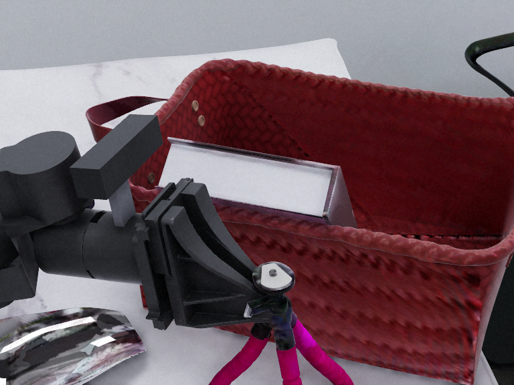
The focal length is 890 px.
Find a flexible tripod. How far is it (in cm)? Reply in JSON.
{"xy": [264, 279], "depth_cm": 66.4}
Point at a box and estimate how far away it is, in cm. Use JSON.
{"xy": [292, 193], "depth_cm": 74.8}
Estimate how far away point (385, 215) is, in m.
1.008
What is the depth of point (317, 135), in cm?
98.8
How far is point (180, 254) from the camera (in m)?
0.672
